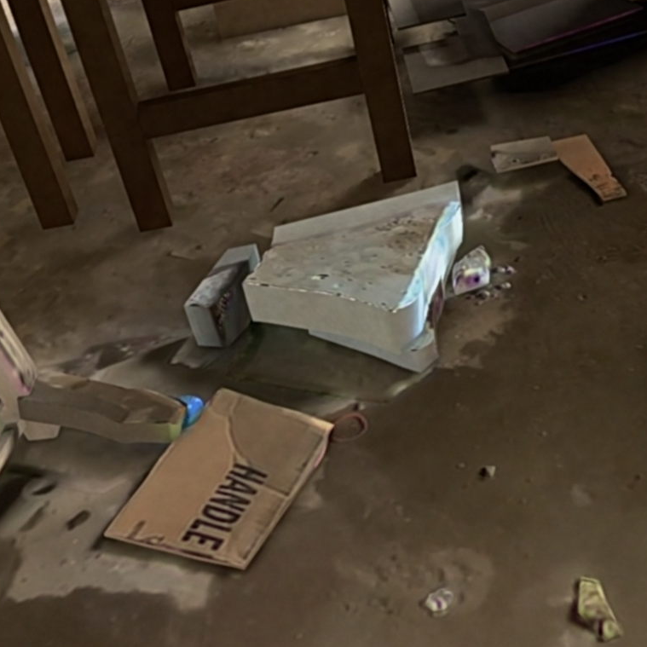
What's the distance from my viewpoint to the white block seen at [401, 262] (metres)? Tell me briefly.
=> The z-distance from the camera to the white block seen at [401, 262] is 1.197 m.
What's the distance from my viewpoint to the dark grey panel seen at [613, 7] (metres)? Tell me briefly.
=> The z-distance from the camera to the dark grey panel seen at [613, 7] is 1.705 m.
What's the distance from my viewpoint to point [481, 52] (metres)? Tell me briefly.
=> The z-distance from the camera to point [481, 52] is 1.620 m.
